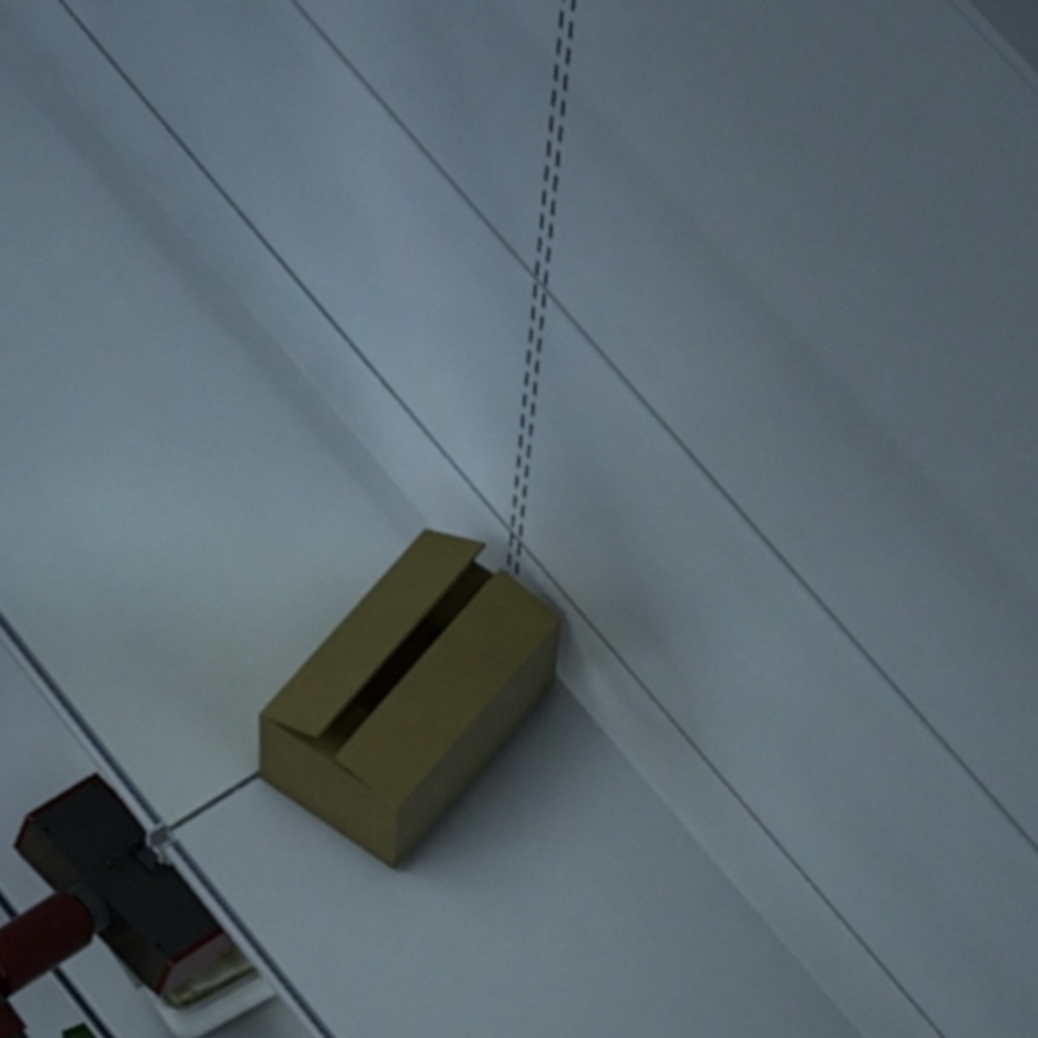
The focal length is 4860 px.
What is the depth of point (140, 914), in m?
3.521
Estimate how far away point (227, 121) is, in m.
3.299
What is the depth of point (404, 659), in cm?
333.8
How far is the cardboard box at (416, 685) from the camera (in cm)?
325.6
